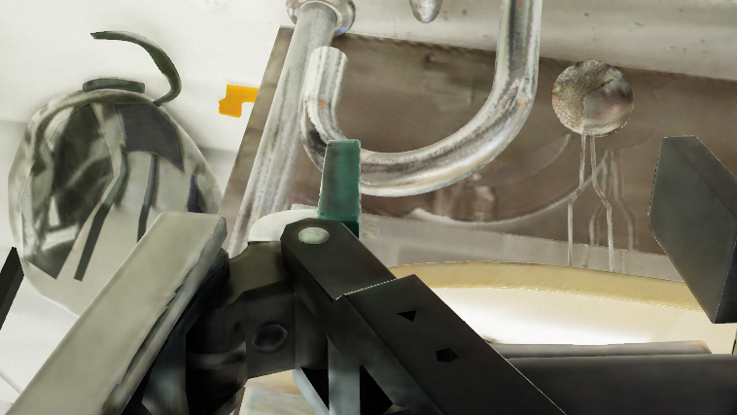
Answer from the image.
Report the depth value at the spot at pixel (x=650, y=222). Reply in plain English. -> Looks like 16.9 cm.
What's the 3D distance the spot at pixel (x=701, y=343) to the hanging ladle at pixel (x=592, y=112)? Reply in plain English. -> 31.3 cm
I'm wondering how far the faucet at pixel (x=401, y=169) is from the spot at pixel (x=20, y=115). Reply in plain English. -> 157.6 cm or so.
What's the depth to the faucet at pixel (x=401, y=169)? Reply in plain English. -> I'd estimate 29.7 cm.
